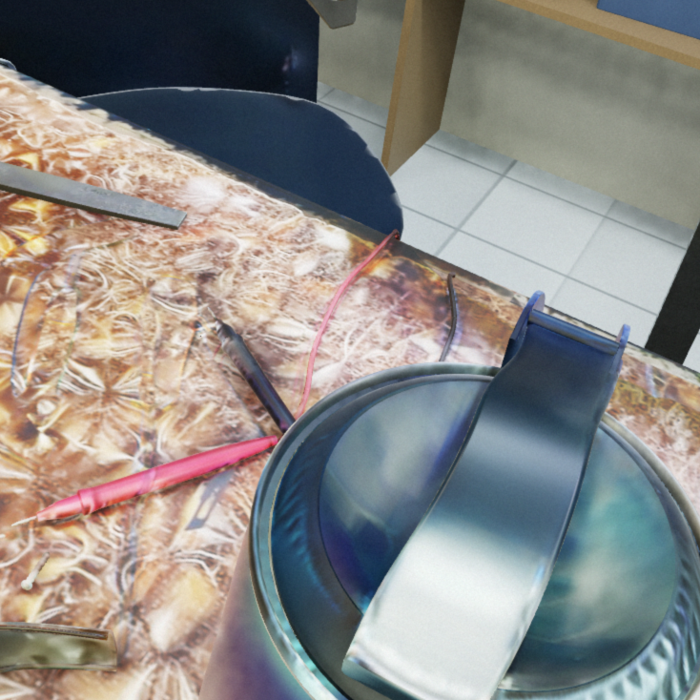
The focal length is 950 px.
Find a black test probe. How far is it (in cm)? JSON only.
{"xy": [264, 390], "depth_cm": 54.4}
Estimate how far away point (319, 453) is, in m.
0.250
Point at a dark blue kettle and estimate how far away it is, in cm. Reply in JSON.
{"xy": [431, 639], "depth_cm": 20.6}
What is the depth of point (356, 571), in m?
0.232
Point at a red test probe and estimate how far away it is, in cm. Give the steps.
Position in the image: (95, 497)
Edges: (13, 525), (276, 437)
Size in the image = sqrt((276 - 13)^2 + (525 - 437)^2) = 277 px
True size ≈ 14.0 cm
Distance = focal length * true size / size in the image = 950 * 14.0 / 277 = 48.0 cm
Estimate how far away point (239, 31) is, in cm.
168.7
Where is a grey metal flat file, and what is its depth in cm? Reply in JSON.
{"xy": [51, 186], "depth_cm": 67.7}
